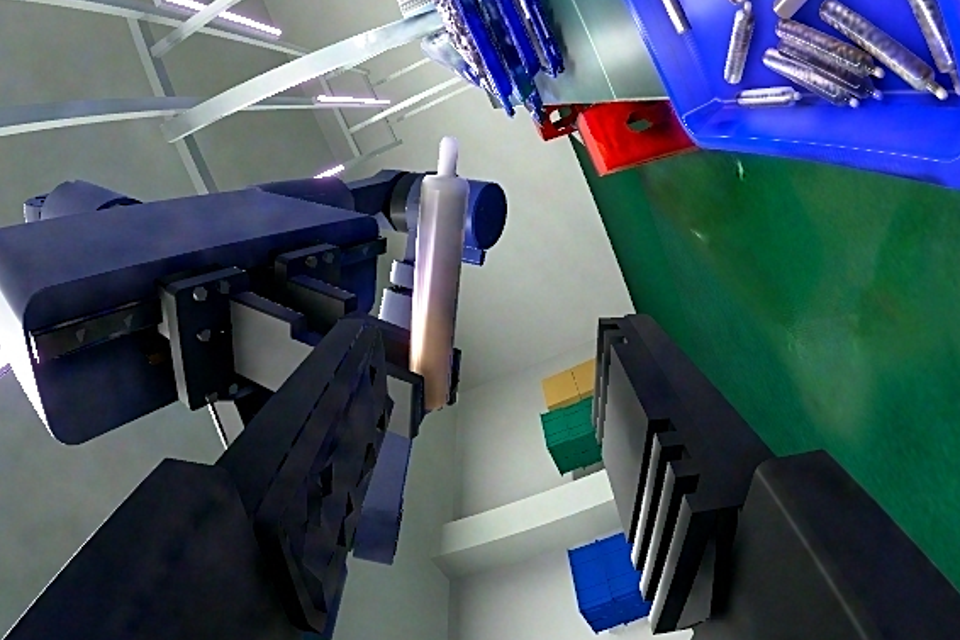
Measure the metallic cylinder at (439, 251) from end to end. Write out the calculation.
Physical size ≈ 6.4 cm
Edges: (426, 408), (449, 137)
Size in the image = sqrt((449 - 426)^2 + (408 - 137)^2) = 272 px
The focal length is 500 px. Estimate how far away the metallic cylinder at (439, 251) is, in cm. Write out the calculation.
Depth = focal length * physical size / size in the image = 500 * 6.4 / 272 = 11.8 cm
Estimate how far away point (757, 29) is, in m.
0.226
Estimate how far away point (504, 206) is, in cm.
49.7
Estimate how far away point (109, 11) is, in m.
1.134
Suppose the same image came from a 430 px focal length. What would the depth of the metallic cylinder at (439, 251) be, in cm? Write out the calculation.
Depth = focal length * physical size / size in the image = 430 * 6.4 / 272 = 10.1 cm
